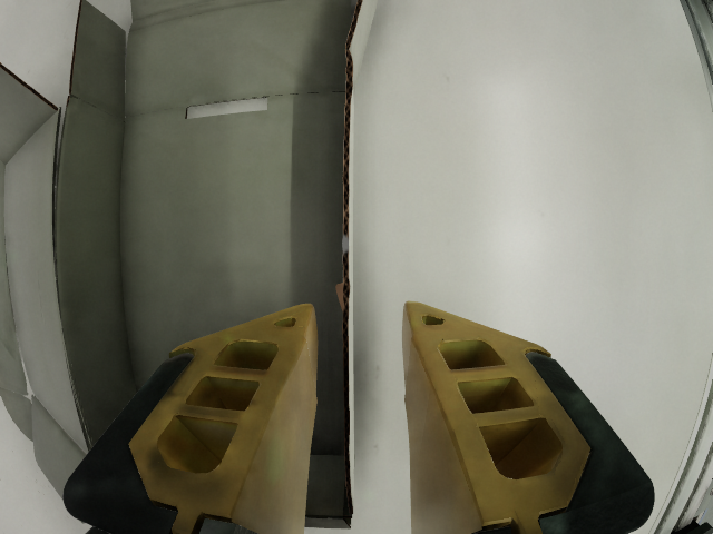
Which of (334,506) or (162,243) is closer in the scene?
(334,506)

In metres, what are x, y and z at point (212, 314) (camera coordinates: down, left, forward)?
(0.018, 0.056, 0.129)

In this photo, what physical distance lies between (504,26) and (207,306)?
6.70 inches

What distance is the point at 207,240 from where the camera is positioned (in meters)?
0.127

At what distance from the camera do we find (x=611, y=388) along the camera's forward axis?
13.4 centimetres

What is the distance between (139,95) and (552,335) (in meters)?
0.201

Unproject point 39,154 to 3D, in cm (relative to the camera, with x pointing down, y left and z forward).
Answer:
(-4.3, 11.9, 9.1)

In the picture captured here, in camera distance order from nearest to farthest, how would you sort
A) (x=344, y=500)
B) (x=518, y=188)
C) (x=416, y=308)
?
(x=416, y=308), (x=344, y=500), (x=518, y=188)

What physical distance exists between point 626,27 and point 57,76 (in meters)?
0.301

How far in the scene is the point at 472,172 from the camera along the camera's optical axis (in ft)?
0.413

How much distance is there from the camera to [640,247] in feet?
0.418

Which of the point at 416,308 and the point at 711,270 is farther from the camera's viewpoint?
the point at 711,270

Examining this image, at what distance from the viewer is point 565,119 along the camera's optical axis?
4.84 inches

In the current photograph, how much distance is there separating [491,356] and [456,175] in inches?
3.22

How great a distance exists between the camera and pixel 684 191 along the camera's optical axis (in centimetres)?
12.4

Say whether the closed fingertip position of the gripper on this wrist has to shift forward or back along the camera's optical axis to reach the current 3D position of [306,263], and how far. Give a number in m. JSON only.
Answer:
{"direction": "forward", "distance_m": 0.035}

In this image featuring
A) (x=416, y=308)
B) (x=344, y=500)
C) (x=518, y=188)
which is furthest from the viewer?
(x=518, y=188)

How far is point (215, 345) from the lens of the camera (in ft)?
0.213

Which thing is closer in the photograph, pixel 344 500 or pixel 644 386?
pixel 344 500

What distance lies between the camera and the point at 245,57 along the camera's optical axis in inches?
4.58

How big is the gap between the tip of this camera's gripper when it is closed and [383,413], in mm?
64

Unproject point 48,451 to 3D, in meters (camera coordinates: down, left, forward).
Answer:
(0.095, 0.159, 0.117)

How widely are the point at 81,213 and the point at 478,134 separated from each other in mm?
151

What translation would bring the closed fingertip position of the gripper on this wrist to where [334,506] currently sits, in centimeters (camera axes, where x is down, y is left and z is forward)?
(6.6, 0.6, 0.6)

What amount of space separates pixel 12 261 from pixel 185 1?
15.0cm

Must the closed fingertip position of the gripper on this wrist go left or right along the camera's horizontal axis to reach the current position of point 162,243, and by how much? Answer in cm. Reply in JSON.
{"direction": "left", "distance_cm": 7.6}

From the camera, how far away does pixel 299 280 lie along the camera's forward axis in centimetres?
12.8
